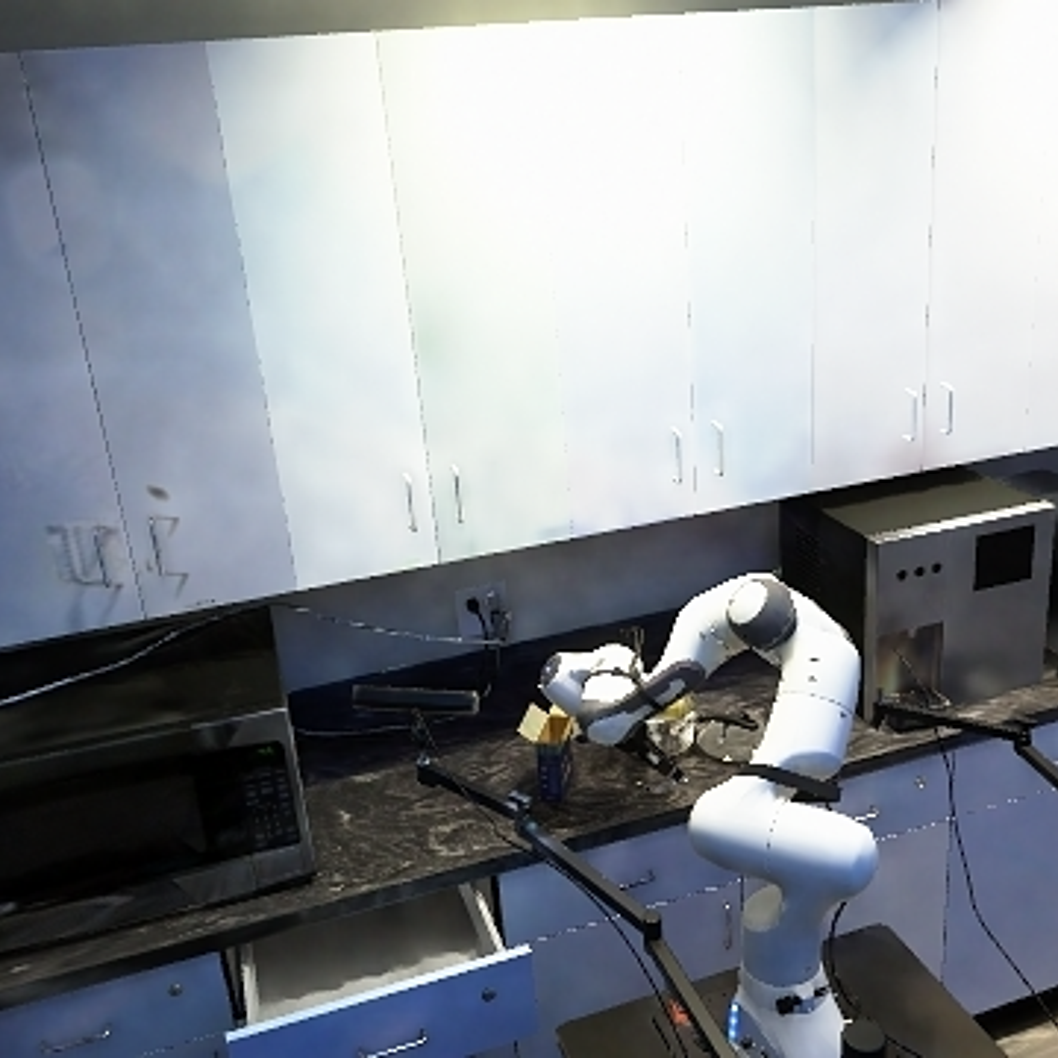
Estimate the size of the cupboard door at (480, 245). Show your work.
Physical size ≈ 91.1 cm
Edges: (454, 27), (517, 549)
Apparent size = √((517 - 454)² + (549 - 27)²) = 526 px
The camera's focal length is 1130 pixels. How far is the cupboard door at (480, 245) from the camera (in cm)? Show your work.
Distance = focal length × physical size / apparent size = 1130 × 91.1 / 526 = 195.7 cm
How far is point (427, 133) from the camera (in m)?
1.872
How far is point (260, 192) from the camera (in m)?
1.817
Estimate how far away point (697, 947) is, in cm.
224.8
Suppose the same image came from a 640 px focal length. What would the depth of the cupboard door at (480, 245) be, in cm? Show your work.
Distance = focal length × physical size / apparent size = 640 × 91.1 / 526 = 110.8 cm
